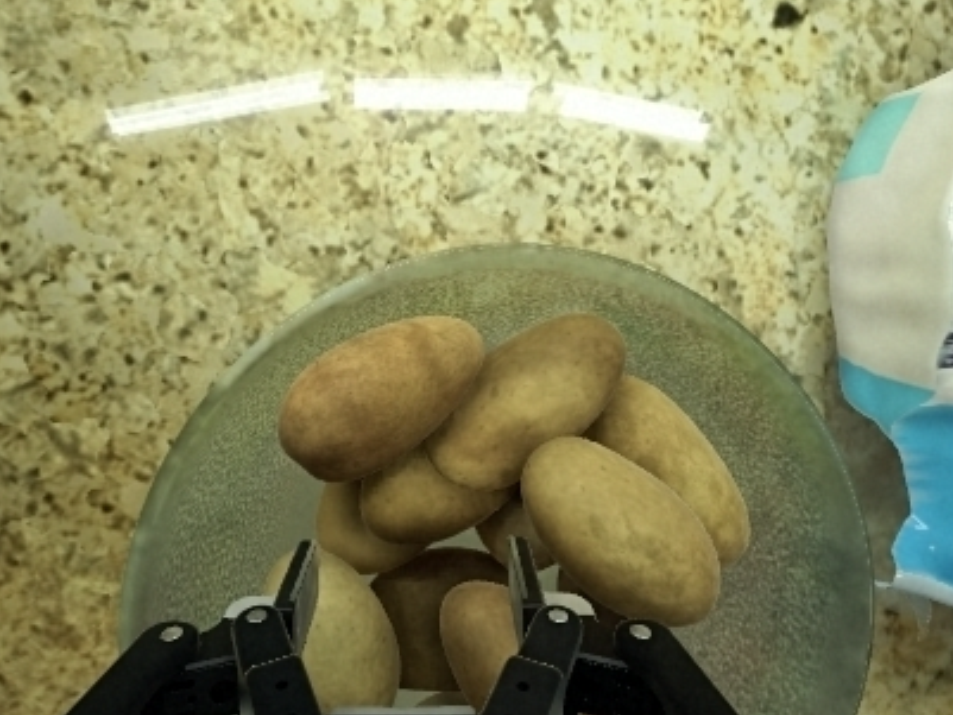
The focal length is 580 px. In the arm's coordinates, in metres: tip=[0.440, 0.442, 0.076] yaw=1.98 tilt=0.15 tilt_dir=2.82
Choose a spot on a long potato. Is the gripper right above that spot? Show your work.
Long potato: at (379, 416)
Going straight down, the gripper lands at: (408, 517)
Error right in the image: about -0.011 m
Error up in the image: about 0.044 m
Image right, in the arm's axes = (cos(yaw), sin(yaw)) = (cos(1.98), sin(1.98)) = (-0.398, 0.917)
Image up, in the arm's axes = (-sin(yaw), cos(yaw)) = (-0.917, -0.398)
Move = error right * image right + error up * image up = -0.011 * (-0.398, 0.917) + 0.044 * (-0.917, -0.398) = (-0.036, -0.028) m
New position = tip + move = (0.440, 0.442) + (-0.036, -0.028) = (0.404, 0.414) m
Distance to move = sqrt((-0.036)^2 + (-0.028)^2) = 0.046 m
Lined up (within 0.02 m)? 0.046 >= 0.02, so no
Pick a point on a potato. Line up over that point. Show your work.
Potato: at (507, 395)
Going straight down, the gripper lands at: (408, 517)
Error right in the image: about 0.040 m
Error up in the image: about 0.049 m
Image right, in the arm's axes = (cos(yaw), sin(yaw)) = (cos(1.98), sin(1.98)) = (-0.398, 0.917)
Image up, in the arm's axes = (-sin(yaw), cos(yaw)) = (-0.917, -0.398)
Move = error right * image right + error up * image up = 0.040 * (-0.398, 0.917) + 0.049 * (-0.917, -0.398) = (-0.061, 0.017) m
New position = tip + move = (0.440, 0.442) + (-0.061, 0.017) = (0.379, 0.459) m
Distance to move = sqrt((-0.061)^2 + 0.017^2) = 0.063 m
Already lined up (within 0.02 m)? 0.063 >= 0.02, so no
